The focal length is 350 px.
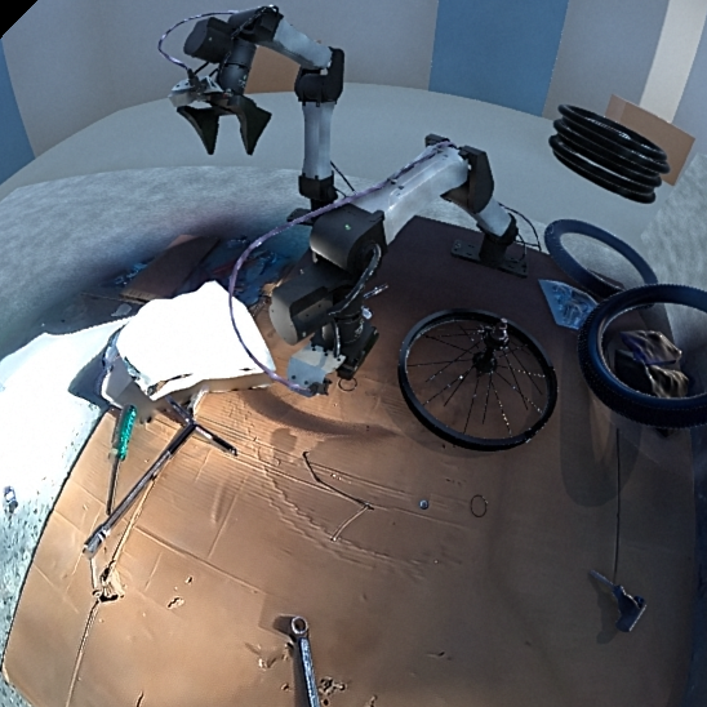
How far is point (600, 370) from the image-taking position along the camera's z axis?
54.3 centimetres

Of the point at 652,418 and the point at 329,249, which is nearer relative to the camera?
the point at 329,249

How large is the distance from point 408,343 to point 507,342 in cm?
17.6

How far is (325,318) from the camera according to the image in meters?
0.424

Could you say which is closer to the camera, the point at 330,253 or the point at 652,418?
the point at 330,253

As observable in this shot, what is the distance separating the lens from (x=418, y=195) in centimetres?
41.6

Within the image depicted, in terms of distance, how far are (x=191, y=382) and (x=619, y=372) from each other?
844 millimetres

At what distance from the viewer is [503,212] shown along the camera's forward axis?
0.642 m

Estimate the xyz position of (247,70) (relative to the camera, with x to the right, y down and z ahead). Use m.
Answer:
(-0.190, -0.479, 0.449)

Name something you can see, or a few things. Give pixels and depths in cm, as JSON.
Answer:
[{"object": "loose cardboard sheet", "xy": [161, 285], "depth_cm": 77.6}, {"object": "white sack", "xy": [156, 339], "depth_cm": 55.3}, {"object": "dark blue tire", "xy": [557, 250], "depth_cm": 81.0}, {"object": "creased package", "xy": [657, 345], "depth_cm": 63.2}]

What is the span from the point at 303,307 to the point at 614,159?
1682 millimetres

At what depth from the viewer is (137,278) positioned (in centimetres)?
80.5

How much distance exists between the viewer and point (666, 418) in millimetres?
400

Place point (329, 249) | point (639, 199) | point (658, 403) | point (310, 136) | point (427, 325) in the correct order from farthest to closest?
point (639, 199) > point (310, 136) > point (427, 325) > point (658, 403) > point (329, 249)

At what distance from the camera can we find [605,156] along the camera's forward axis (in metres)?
1.167

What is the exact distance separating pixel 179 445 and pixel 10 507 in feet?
1.405

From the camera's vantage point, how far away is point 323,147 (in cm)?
74.0

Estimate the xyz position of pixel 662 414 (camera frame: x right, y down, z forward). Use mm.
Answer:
(493, 90, 407)
